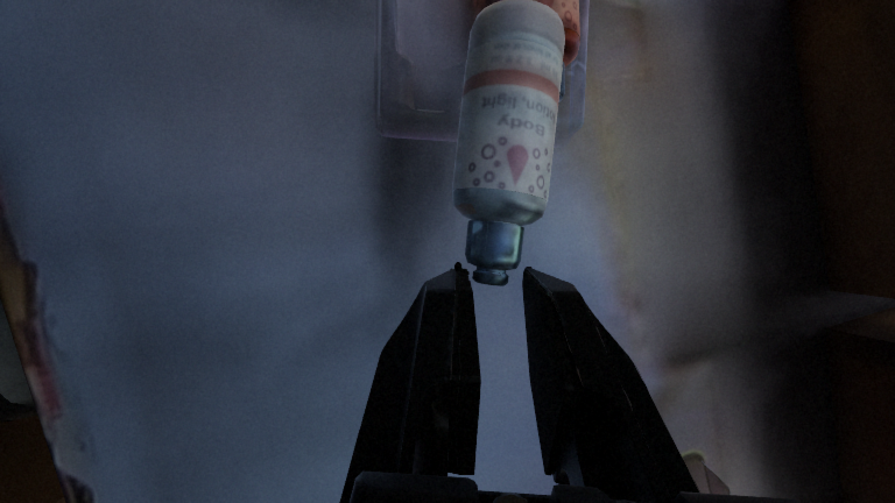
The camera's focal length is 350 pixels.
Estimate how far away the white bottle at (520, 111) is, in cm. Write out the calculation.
Physical size ≈ 2.7 cm
Edge pixels: (461, 105), (556, 116)
Size in pixels = √((556 − 461)² + (116 − 105)²) = 96 px
Distance from the camera = focal length × physical size / size in pixels = 350 × 2.7 / 96 = 9.8 cm
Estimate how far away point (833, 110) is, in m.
0.162
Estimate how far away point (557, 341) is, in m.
0.063
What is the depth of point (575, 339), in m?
0.063
